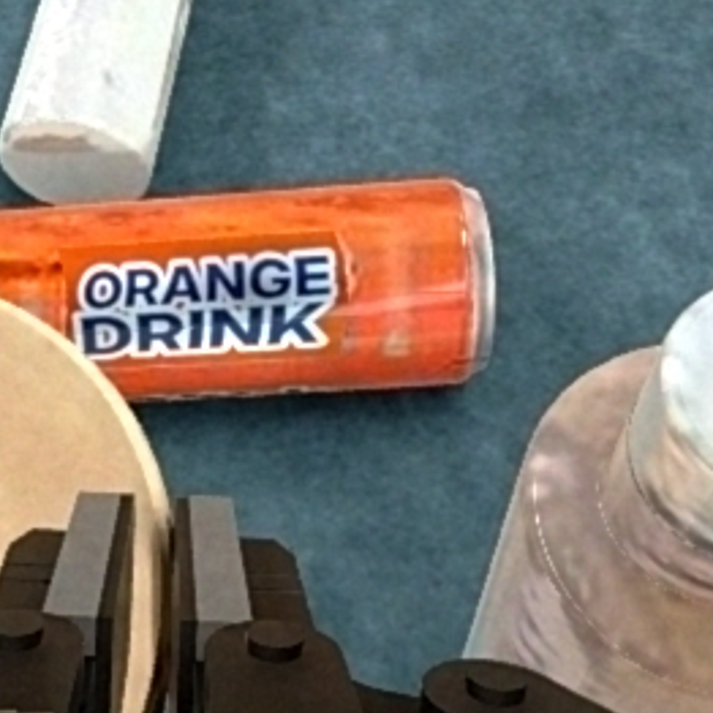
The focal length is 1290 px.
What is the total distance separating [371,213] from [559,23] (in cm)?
14.6

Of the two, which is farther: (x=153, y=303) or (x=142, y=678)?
(x=153, y=303)

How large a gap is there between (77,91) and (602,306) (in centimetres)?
16.6

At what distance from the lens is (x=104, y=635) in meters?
0.12

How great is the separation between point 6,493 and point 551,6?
31.1 cm

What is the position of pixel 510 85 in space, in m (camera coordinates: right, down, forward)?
(0.049, -0.088, 0.434)

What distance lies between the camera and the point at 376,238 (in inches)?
13.18

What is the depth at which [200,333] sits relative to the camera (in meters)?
0.33

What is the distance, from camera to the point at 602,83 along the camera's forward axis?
0.43 m

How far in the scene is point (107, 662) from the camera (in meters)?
0.12

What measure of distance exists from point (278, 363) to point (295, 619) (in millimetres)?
211

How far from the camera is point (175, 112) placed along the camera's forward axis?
0.43 m

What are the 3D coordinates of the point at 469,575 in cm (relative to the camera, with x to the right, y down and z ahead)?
(2.9, 5.8, 34.9)

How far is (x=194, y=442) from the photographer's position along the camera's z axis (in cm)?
36.6

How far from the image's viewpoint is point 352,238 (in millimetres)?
335
